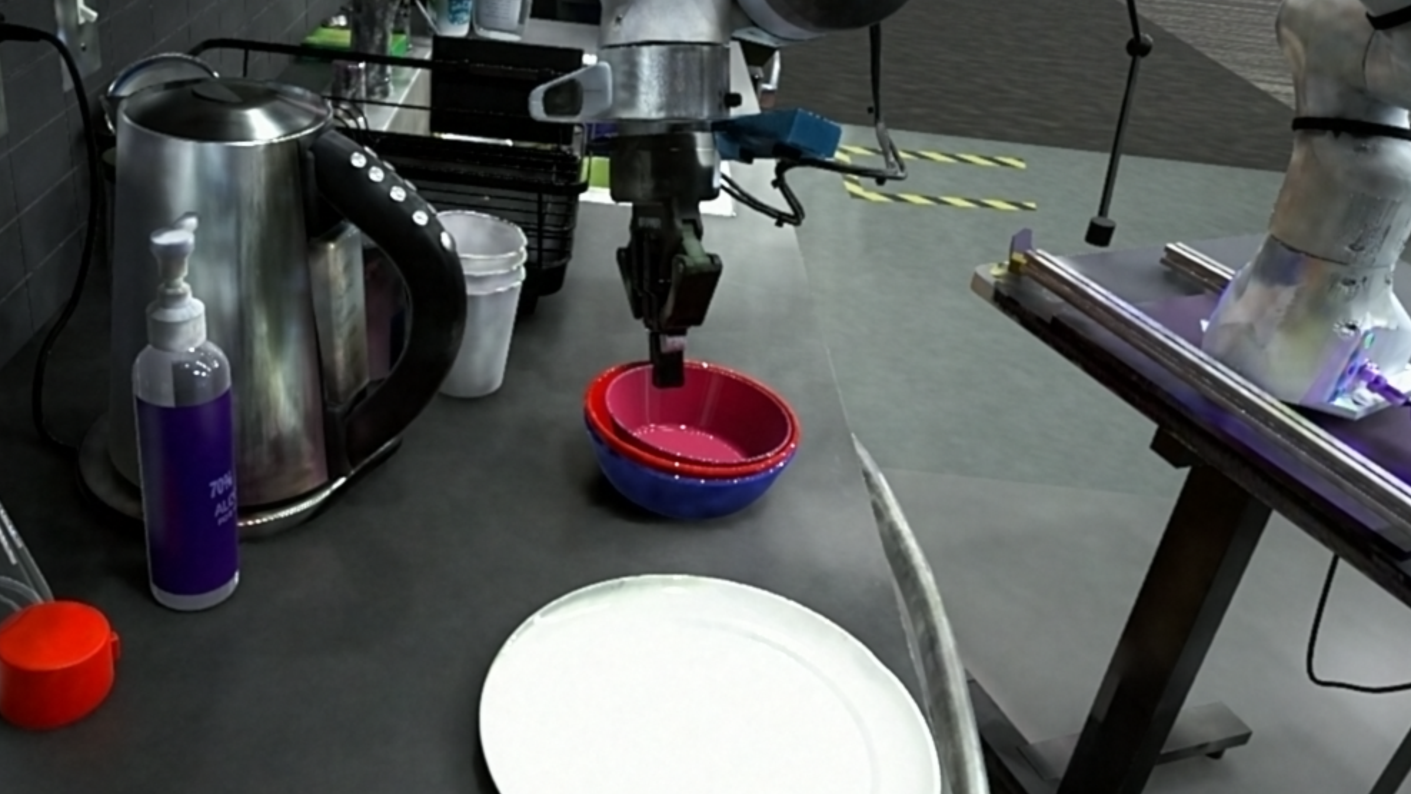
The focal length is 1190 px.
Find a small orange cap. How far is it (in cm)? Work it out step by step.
Position in the image: (59, 671)
Endpoints: (51, 602), (63, 725)
Size in the image = sqrt((63 - 51)^2 + (725 - 602)^2) = 124 px
Actual size: about 6.0 cm
Depth = focal length * actual size / size in the image = 1190 * 6.0 / 124 = 57.6 cm
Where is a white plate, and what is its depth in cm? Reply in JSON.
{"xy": [761, 747], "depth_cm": 59.4}
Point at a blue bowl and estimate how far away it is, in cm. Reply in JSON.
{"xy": [748, 489], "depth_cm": 74.1}
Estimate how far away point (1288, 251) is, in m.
1.11
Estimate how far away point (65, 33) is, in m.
0.87
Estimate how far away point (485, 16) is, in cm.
173.5
